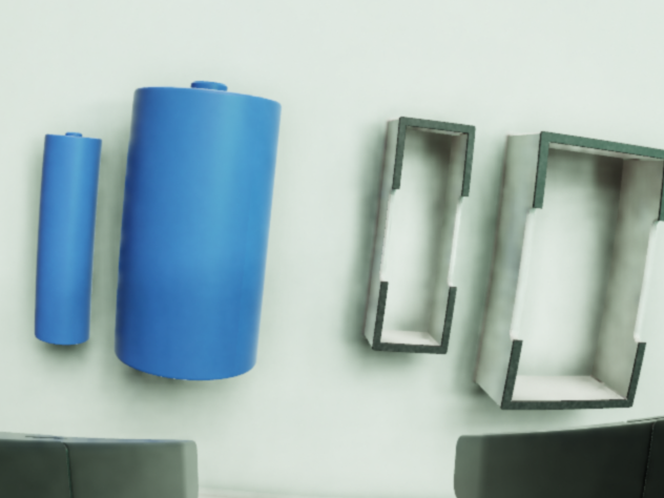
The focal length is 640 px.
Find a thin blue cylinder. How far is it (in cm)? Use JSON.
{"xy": [59, 204], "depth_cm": 13.9}
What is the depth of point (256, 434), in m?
0.16
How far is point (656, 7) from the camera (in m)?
0.16
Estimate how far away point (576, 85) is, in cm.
15.6
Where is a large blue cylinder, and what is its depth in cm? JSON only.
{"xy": [185, 200], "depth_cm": 12.2}
